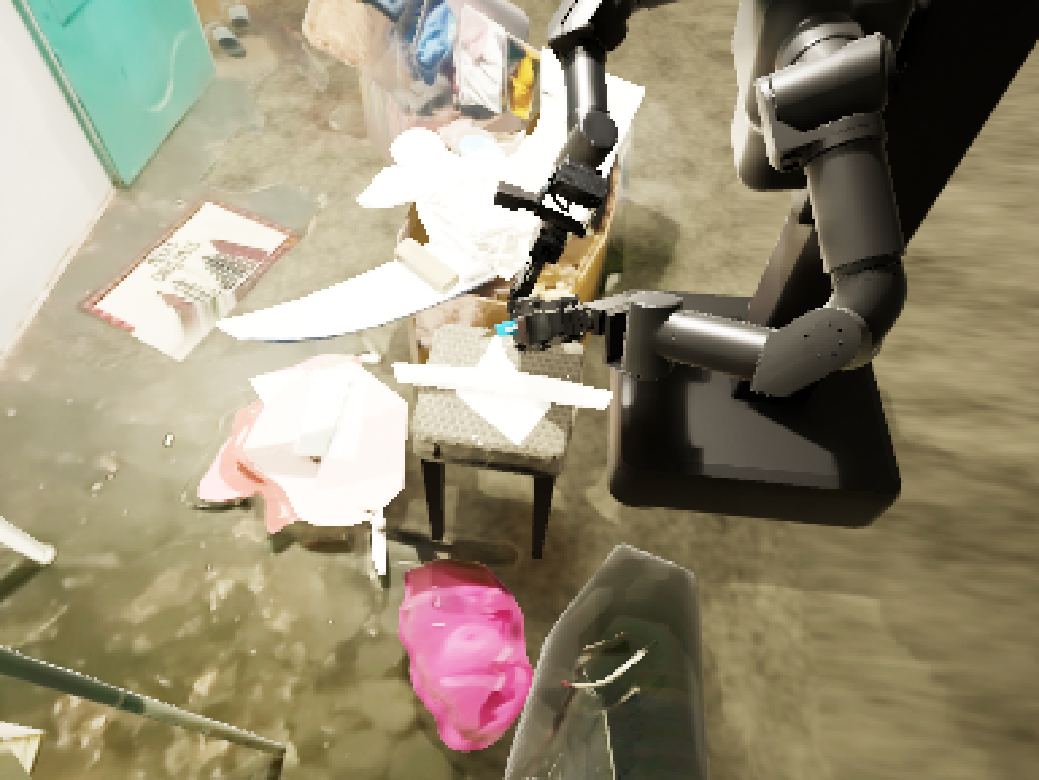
The pink bag width? Tell me briefly.
=> Around 25 cm across.
Looking at this photo, what's the depth of the white foam bar? Answer in a sentence.
=> The white foam bar sits about 134 cm away.
Distance of the white foam bar at <511, 384> relative to the wicker stool at <454, 430>? Tell me briefly.
=> About 15 cm apart.
Find the depth of the pink bag. Tell me briefly.
=> Around 140 cm.
